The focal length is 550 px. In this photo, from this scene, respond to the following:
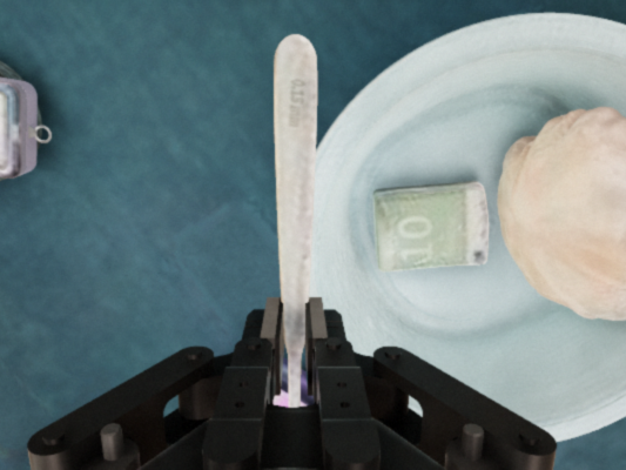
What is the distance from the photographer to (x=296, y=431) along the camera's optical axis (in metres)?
0.136

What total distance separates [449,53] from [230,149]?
0.167 meters

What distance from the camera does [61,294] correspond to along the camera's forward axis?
1.385 ft

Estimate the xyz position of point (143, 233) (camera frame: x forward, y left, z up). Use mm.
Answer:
(405, 126, 1)

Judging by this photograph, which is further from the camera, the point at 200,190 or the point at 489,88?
the point at 200,190

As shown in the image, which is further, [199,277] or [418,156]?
[199,277]

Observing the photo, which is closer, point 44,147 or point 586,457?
point 44,147

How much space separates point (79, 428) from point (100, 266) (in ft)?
0.981

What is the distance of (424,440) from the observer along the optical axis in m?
0.156

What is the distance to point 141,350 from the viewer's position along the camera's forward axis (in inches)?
17.18

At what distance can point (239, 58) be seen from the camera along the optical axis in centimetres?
36.5

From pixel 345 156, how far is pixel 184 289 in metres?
0.187

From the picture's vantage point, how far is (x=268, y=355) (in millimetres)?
170

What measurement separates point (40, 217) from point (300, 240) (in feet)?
0.925

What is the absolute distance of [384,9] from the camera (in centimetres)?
35.4

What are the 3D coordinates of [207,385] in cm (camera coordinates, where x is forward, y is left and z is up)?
(16.7, 3.2, -4.6)

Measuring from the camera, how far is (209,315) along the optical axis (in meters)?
0.425
